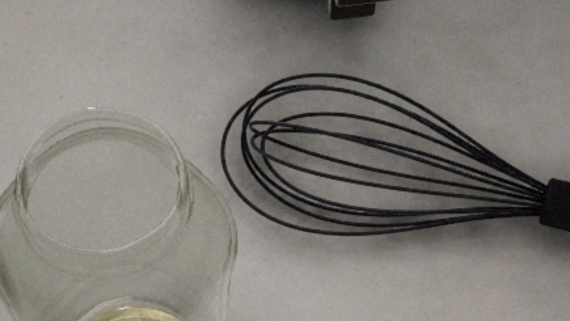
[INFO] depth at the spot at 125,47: 0.82 m.
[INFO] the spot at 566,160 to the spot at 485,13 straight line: 0.09 m.
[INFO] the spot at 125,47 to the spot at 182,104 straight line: 0.04 m.
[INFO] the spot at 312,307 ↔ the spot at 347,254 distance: 0.03 m.
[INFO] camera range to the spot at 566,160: 0.80 m.
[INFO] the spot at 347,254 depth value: 0.77 m.
